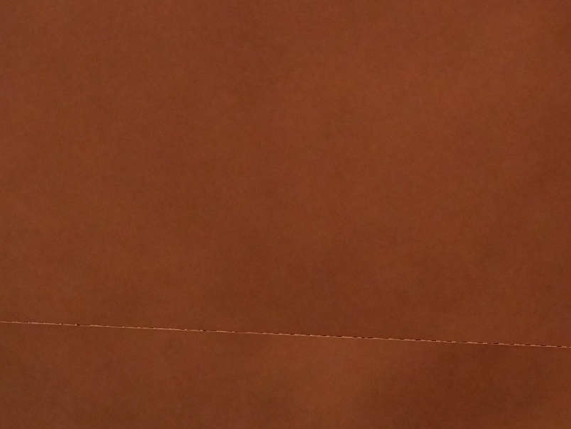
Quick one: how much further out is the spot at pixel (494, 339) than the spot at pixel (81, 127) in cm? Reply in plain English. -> Seen from the camera, the spot at pixel (494, 339) lies further off than the spot at pixel (81, 127) by about 5.9 cm.
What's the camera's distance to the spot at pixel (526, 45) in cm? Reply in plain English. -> From where the picture was taken, the spot at pixel (526, 45) is about 20.0 cm away.
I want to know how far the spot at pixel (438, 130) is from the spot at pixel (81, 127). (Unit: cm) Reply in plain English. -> distance from the spot at pixel (438, 130) to the spot at pixel (81, 127) is roughly 13.0 cm
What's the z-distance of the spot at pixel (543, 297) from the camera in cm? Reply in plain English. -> In this image, the depth of the spot at pixel (543, 297) is roughly 25.5 cm.
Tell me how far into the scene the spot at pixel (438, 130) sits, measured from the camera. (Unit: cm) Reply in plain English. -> The spot at pixel (438, 130) is at a depth of 21.4 cm.
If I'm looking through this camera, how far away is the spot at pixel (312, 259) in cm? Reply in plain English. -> From where the picture was taken, the spot at pixel (312, 259) is about 23.8 cm away.
